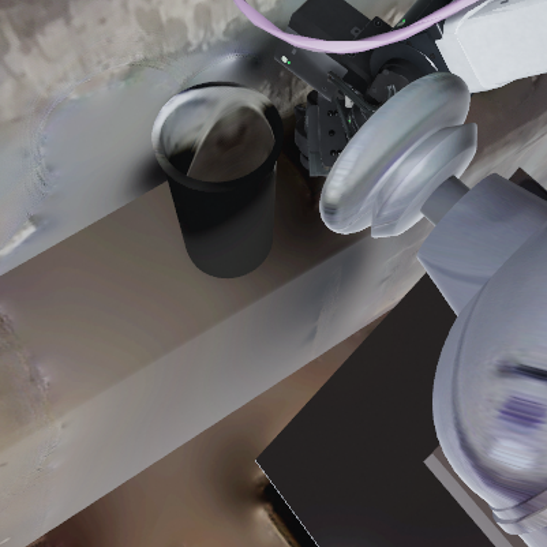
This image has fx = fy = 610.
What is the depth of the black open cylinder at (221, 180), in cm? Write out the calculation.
Physical size ≈ 9.7 cm
Edges: (167, 180), (275, 180)
Apparent size = 275 - 167 = 108 px
Distance = focal length * physical size / apparent size = 610 * 9.7 / 108 = 54.8 cm
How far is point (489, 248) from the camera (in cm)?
26.7
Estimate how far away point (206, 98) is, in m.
0.569
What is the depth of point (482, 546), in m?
0.370
